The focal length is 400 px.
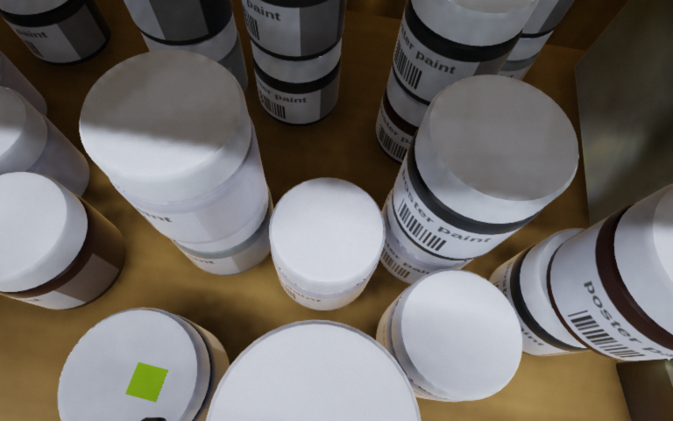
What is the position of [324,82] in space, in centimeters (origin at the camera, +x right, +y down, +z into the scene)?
(-0.6, -6.7, 21.0)

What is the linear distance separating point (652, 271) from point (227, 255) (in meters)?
0.145

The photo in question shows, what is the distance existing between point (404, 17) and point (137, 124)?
11.3 cm

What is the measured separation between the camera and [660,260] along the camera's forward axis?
10.4cm

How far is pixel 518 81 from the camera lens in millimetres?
126

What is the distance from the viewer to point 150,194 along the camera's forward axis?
11.3cm

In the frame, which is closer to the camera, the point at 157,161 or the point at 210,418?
the point at 210,418

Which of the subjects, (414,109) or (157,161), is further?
(414,109)

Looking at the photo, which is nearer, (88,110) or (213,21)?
(88,110)

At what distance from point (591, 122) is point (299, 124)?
172 mm

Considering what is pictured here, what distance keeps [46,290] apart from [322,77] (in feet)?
0.511

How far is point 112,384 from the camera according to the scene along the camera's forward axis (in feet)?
0.430

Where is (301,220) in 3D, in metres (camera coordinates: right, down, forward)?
(-0.014, 0.004, 0.158)

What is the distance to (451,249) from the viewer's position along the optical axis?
0.468 ft

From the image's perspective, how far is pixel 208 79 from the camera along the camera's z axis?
0.389 ft

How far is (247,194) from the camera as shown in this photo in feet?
0.452

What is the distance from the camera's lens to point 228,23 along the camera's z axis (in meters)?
0.199
